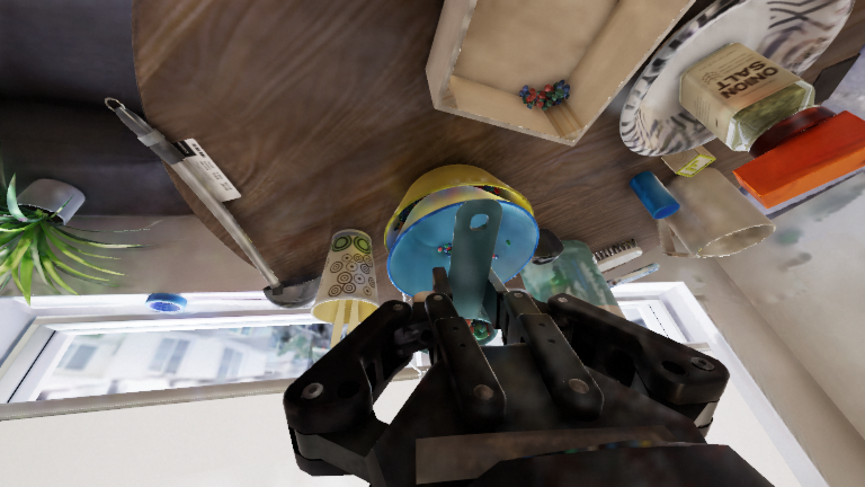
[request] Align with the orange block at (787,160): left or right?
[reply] right
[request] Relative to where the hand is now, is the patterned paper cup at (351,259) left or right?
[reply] left
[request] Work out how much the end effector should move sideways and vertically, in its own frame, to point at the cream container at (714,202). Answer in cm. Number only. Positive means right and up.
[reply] 34.2, 1.7
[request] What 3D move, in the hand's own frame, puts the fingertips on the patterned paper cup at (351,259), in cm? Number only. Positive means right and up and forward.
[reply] -10.9, -5.8, 18.7
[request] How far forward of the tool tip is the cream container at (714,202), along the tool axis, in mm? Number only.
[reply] 154
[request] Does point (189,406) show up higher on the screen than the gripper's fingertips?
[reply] Nope
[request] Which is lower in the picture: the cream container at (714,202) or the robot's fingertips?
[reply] The robot's fingertips
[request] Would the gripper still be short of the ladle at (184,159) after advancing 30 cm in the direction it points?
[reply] Nope
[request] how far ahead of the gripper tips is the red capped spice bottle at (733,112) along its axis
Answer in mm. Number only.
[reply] 66
